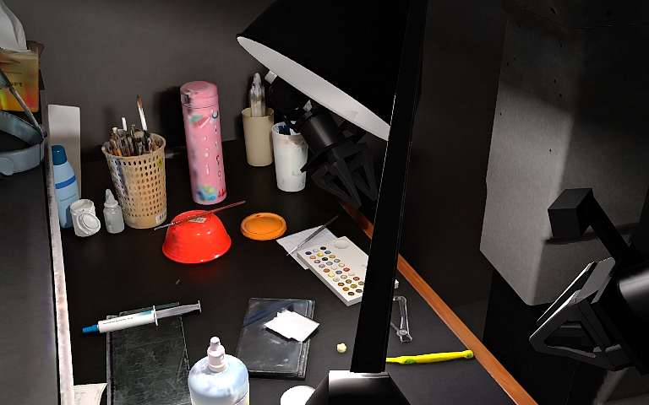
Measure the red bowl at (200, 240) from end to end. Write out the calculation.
True size ~ 10.9 cm
Endpoints: (162, 251), (226, 232)
Size in pixels = sqrt((226 - 162)**2 + (251 - 232)**2) = 67 px
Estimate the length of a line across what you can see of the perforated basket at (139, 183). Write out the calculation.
True size ~ 9.3 cm
Endpoints: (110, 172), (164, 154)
Size in pixels = sqrt((164 - 110)**2 + (172 - 154)**2) = 57 px
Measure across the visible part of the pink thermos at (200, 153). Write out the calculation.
True size ~ 6.2 cm
Endpoints: (187, 155), (222, 152)
Size in pixels = sqrt((222 - 187)**2 + (155 - 152)**2) = 35 px
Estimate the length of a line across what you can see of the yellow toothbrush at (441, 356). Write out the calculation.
True size ~ 11.3 cm
Endpoints: (388, 361), (473, 354)
Size in pixels = sqrt((473 - 388)**2 + (361 - 354)**2) = 85 px
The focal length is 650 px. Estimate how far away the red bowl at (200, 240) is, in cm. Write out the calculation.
Depth = focal length * true size / size in pixels = 650 * 10.9 / 67 = 105.7 cm
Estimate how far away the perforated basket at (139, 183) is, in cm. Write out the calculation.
Depth = focal length * true size / size in pixels = 650 * 9.3 / 57 = 106.1 cm
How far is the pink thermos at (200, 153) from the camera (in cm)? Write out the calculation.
Depth = focal length * true size / size in pixels = 650 * 6.2 / 35 = 115.1 cm
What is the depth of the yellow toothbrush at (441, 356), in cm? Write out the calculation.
Depth = focal length * true size / size in pixels = 650 * 11.3 / 85 = 86.4 cm
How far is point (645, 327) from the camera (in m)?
0.492
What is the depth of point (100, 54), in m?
1.386
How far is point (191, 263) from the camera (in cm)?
104.3
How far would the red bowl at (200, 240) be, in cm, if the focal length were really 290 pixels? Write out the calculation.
Depth = focal length * true size / size in pixels = 290 * 10.9 / 67 = 47.2 cm
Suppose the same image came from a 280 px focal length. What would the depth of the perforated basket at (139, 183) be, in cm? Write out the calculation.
Depth = focal length * true size / size in pixels = 280 * 9.3 / 57 = 45.7 cm
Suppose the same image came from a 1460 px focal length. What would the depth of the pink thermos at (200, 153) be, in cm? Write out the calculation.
Depth = focal length * true size / size in pixels = 1460 * 6.2 / 35 = 258.6 cm
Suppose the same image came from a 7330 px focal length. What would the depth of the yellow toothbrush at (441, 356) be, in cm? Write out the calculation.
Depth = focal length * true size / size in pixels = 7330 * 11.3 / 85 = 974.5 cm
